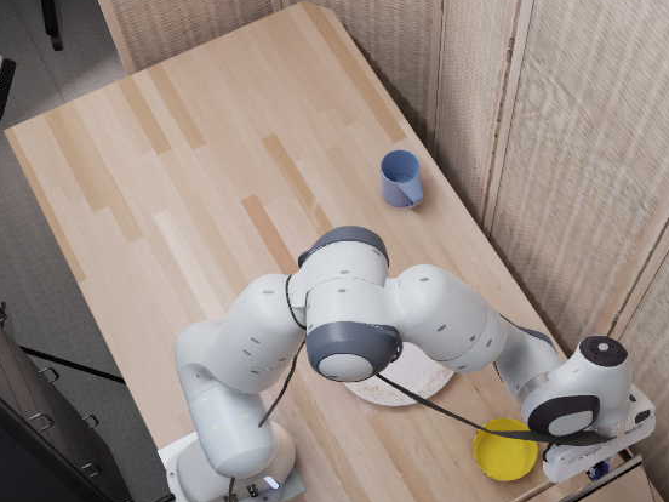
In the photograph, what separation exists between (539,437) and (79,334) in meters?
1.705

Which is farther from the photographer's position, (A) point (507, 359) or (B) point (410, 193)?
(B) point (410, 193)

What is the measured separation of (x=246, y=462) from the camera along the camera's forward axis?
58.25 inches

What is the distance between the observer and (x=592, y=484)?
5.446 ft

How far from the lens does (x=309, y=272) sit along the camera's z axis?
4.417ft

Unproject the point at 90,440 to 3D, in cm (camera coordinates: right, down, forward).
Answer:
(-55.4, 43.3, 234.2)

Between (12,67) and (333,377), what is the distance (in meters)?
0.713

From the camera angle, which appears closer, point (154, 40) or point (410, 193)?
point (410, 193)

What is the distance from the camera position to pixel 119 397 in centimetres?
277.9

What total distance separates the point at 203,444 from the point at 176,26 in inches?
43.83

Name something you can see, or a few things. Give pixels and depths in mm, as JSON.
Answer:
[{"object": "blue cup", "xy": [401, 188], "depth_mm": 2021}]

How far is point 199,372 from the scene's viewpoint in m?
1.507

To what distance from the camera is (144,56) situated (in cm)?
231.9

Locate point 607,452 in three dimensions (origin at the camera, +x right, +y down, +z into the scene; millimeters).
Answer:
(444, 328, 1620)

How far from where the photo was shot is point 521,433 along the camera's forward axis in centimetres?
149.1

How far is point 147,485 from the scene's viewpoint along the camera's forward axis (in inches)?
104.77

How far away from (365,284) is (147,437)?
5.201ft
